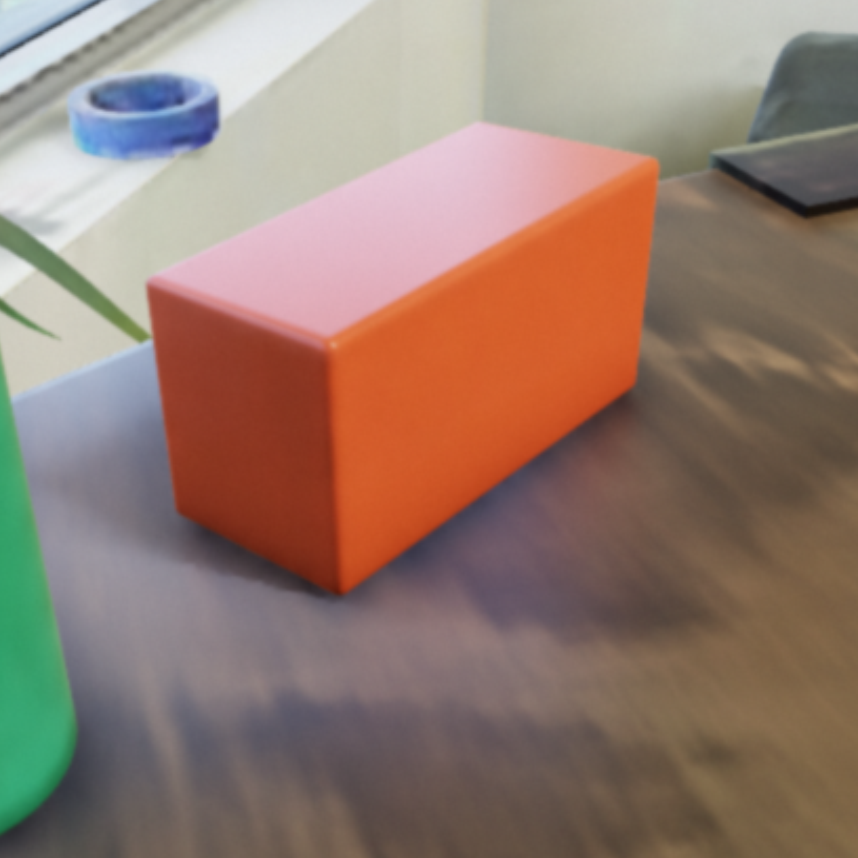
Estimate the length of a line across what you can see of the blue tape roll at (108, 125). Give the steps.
Actual size ≈ 9.8 cm
Edges: (69, 119), (220, 109)
Apparent size = sqrt((220 - 69)^2 + (119 - 109)^2) = 151 px
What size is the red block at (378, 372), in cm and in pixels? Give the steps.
Actual size ≈ 6.6 cm
Edges: (170, 471), (649, 244)
Apparent size = sqrt((649 - 170)^2 + (471 - 244)^2) = 530 px
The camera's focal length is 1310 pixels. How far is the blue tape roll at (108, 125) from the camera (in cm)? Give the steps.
Distance = focal length * actual size / apparent size = 1310 * 9.8 / 151 = 85.0 cm
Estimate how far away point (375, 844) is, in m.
0.12
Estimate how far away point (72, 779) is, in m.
0.13
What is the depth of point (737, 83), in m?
1.39
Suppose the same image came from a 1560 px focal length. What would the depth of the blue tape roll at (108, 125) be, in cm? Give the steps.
Distance = focal length * actual size / apparent size = 1560 * 9.8 / 151 = 101.2 cm
